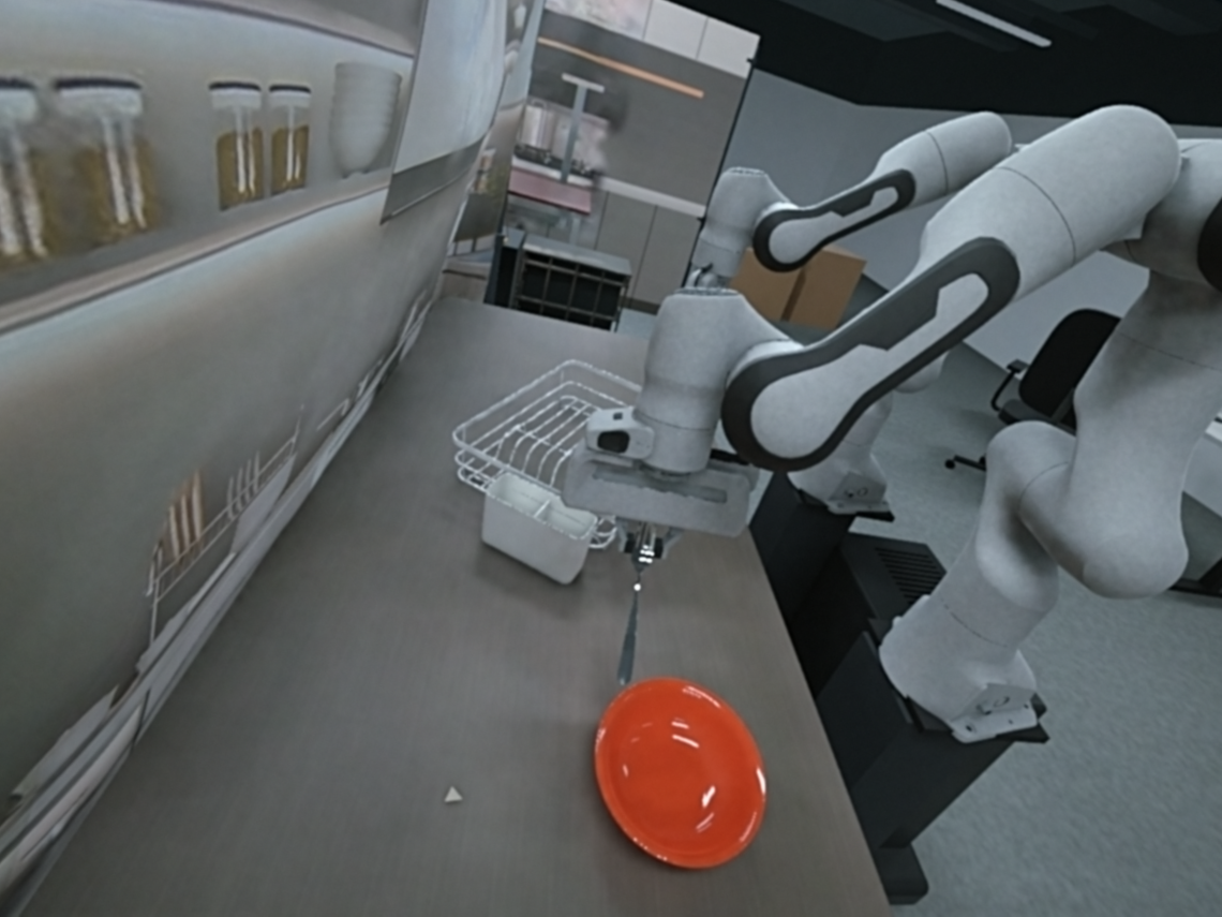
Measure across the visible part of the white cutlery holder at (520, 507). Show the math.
Actual size ~ 15.4 cm
Edge pixels: (484, 502), (586, 552)
Size in the image = sqrt((586 - 484)**2 + (552 - 502)**2) = 114 px
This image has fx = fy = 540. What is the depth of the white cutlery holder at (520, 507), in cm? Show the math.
Depth = focal length * actual size / size in the image = 540 * 15.4 / 114 = 72.9 cm
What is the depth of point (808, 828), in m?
0.569
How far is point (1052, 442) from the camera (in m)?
0.652
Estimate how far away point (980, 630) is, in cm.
67.9
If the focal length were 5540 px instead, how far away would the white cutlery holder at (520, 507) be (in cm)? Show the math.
Depth = focal length * actual size / size in the image = 5540 * 15.4 / 114 = 748.4 cm
